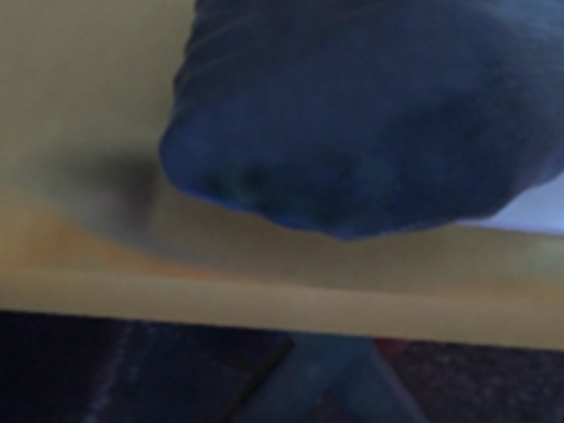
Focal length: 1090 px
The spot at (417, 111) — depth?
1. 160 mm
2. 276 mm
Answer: 2
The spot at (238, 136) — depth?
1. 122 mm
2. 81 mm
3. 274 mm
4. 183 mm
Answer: 3
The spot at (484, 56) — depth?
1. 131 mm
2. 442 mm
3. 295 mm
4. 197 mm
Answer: 3
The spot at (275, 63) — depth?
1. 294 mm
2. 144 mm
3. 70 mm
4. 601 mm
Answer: 1
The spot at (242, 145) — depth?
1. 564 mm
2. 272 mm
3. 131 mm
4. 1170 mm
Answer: 2
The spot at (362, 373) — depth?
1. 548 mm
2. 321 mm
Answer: 1
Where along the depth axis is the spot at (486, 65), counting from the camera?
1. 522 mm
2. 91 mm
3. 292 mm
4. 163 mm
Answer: 3
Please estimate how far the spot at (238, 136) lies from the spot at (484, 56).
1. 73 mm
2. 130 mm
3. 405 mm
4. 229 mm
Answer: 1
